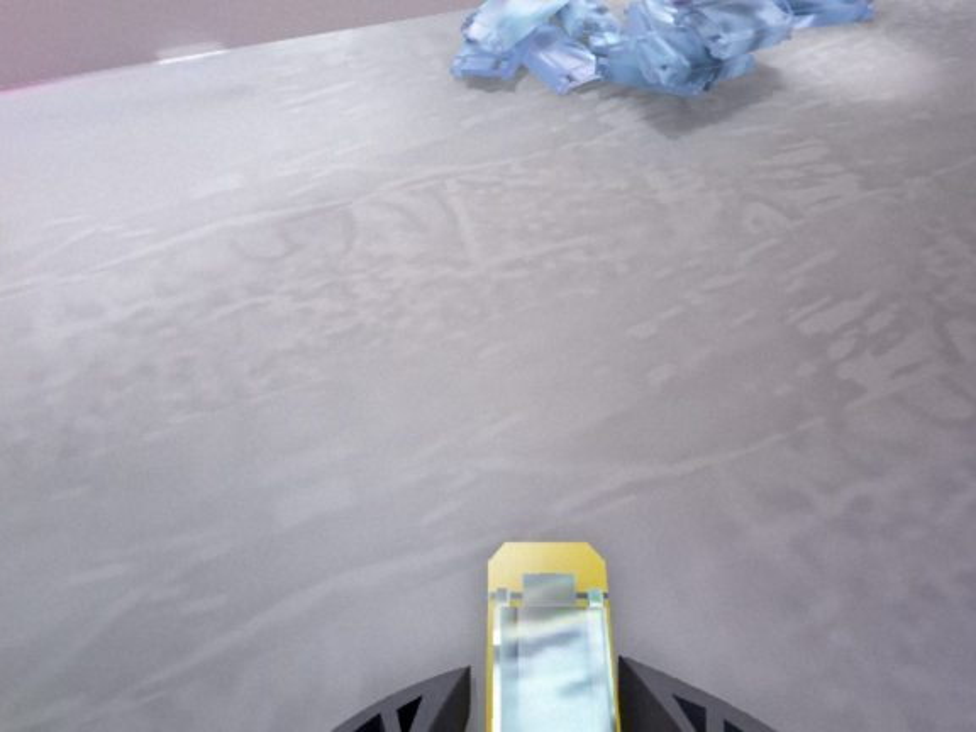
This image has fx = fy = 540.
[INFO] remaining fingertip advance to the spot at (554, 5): 0.12 m.
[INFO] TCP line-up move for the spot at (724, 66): Right by 0.08 m; up by 0.18 m.
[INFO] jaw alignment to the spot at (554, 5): Right by 0.01 m; up by 0.22 m.
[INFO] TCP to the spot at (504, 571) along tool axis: 0.01 m.
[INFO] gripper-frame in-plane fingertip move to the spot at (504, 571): Left by 0.01 m; up by 0.02 m.
